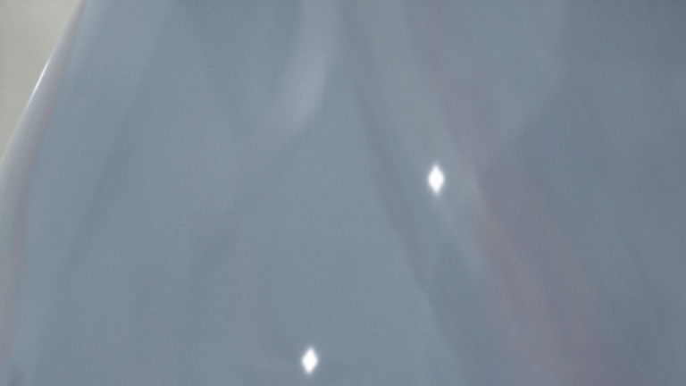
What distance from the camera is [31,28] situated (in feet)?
0.56

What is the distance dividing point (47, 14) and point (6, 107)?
0.03m

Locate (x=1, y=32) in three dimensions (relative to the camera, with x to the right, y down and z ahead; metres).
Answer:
(-0.089, -0.042, 0.171)

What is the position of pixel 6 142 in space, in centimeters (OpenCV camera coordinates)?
(-8.9, -1.3, 17.4)

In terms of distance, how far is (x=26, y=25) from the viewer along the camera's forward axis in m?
0.17

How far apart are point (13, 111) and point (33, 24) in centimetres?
2.3

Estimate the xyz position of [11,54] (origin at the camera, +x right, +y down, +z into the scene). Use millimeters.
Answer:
(-87, -36, 172)

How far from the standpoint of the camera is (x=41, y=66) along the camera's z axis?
0.567ft

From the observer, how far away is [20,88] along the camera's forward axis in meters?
0.17

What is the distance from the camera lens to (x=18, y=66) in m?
0.17

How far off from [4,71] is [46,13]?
0.02m

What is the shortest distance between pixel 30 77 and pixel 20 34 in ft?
0.04

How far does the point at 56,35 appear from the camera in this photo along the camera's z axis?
172 mm

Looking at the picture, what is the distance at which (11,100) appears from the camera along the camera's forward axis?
17.3 cm

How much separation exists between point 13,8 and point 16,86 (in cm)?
2.0

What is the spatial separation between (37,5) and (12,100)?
2.5 centimetres

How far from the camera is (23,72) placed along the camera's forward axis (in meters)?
0.17

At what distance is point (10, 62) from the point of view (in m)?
0.17
